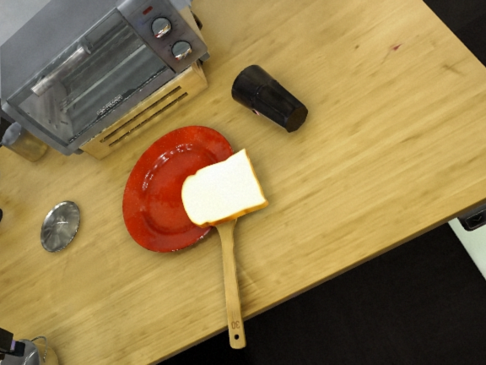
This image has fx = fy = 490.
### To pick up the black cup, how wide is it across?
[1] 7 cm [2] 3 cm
[1] 7 cm

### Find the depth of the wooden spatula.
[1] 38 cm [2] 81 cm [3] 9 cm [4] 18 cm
[2] 81 cm

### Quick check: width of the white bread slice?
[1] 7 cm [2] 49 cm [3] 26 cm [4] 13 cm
[4] 13 cm

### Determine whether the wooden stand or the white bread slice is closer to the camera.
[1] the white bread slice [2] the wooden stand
[1] the white bread slice

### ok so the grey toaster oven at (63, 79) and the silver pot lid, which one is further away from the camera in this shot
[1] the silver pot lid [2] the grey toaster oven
[1] the silver pot lid

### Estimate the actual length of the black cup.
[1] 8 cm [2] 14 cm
[2] 14 cm

